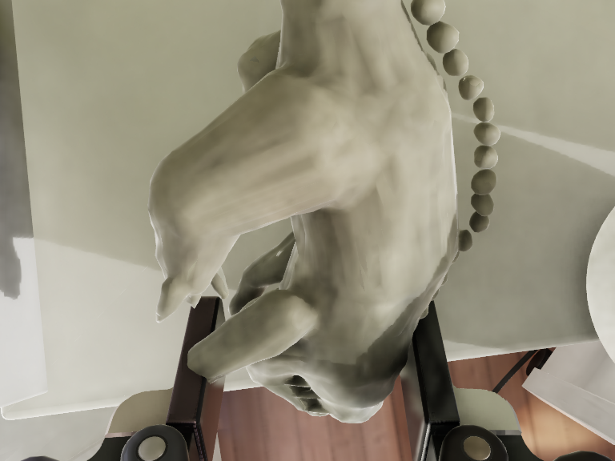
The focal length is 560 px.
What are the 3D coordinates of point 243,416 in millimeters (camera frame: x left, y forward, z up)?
(117, 1036, -343)

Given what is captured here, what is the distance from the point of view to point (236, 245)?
0.212 meters

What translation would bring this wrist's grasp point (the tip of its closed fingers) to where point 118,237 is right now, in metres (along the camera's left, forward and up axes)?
(0.074, 0.070, 0.020)

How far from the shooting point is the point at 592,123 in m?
0.203

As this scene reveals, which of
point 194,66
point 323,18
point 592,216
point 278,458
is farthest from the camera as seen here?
point 278,458

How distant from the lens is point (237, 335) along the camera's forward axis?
112 millimetres

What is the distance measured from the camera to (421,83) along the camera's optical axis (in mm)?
90

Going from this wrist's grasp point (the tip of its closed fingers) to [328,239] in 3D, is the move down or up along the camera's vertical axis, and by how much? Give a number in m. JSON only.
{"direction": "up", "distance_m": 0.021}

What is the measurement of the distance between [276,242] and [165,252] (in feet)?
0.388

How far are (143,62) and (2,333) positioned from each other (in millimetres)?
114

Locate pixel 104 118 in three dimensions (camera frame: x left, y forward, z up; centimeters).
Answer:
(8.0, 22.2, 4.4)

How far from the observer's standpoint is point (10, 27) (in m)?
0.228

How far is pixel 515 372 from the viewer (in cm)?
99.4

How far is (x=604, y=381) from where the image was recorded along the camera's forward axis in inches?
27.51

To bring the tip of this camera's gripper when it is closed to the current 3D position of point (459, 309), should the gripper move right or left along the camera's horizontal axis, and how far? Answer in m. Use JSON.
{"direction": "right", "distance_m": 0.053}

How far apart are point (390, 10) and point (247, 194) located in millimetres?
35

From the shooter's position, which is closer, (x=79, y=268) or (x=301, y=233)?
(x=301, y=233)

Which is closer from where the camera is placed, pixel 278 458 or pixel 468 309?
pixel 468 309

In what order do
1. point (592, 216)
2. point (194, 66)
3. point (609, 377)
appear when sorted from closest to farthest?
point (592, 216) → point (194, 66) → point (609, 377)

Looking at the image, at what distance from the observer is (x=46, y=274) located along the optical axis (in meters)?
0.219

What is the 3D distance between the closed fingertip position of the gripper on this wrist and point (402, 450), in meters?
0.949

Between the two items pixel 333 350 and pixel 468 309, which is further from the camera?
pixel 468 309

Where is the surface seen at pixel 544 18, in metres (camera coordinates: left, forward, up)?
(-0.088, 0.208, 0.079)

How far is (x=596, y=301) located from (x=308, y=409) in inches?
3.49

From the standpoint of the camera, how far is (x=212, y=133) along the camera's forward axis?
85 millimetres

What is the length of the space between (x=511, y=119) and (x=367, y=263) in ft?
0.431

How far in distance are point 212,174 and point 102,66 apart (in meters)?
0.167
